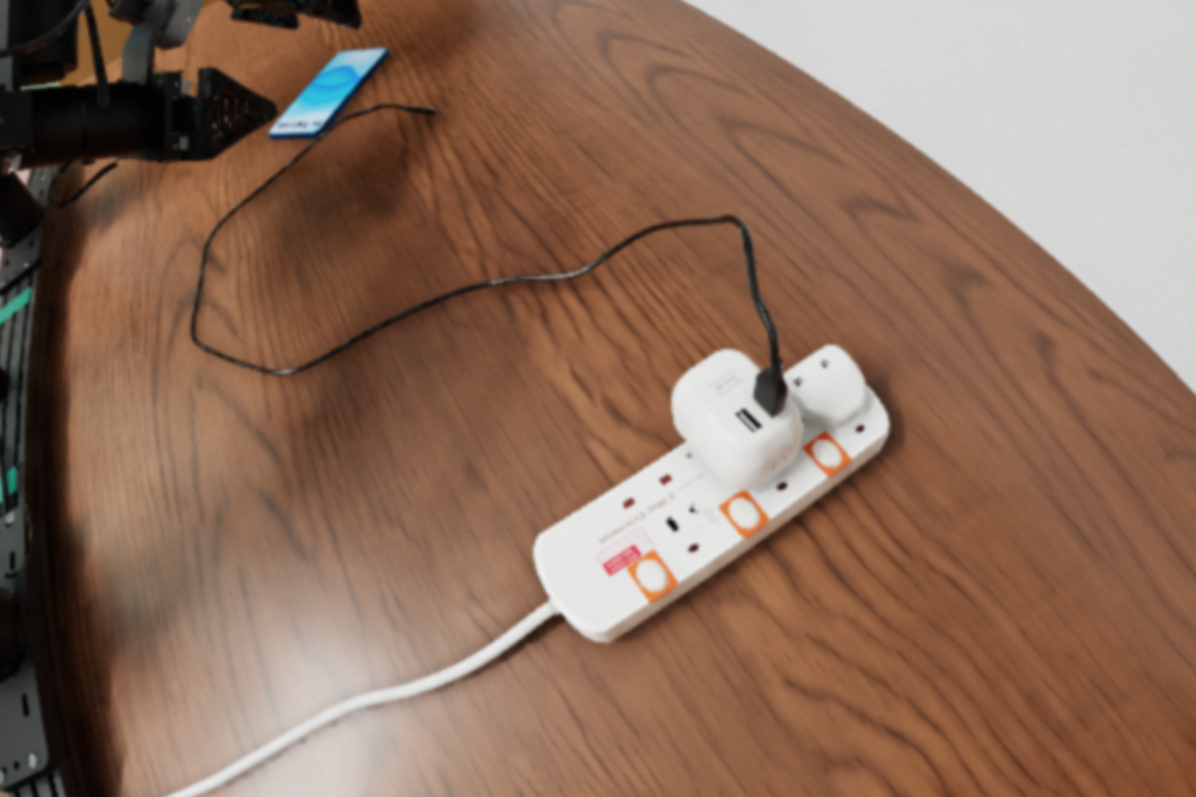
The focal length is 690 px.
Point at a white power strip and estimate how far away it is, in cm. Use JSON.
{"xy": [635, 575], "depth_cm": 31.9}
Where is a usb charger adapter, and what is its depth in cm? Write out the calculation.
Pixel: (709, 399)
Edges: (692, 367), (782, 469)
Apparent span = √((782 - 692)² + (469 - 367)²) = 136 px
Real span ≈ 6.7 cm
Depth = focal length · real span / apparent span = 690 · 6.7 / 136 = 34.0 cm
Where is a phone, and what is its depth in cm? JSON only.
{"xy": [321, 89], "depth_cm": 65.3}
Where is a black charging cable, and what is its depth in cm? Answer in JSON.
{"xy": [742, 226], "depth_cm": 29.7}
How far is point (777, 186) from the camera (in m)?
0.492
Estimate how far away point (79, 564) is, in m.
0.376
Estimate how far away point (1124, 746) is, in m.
0.250
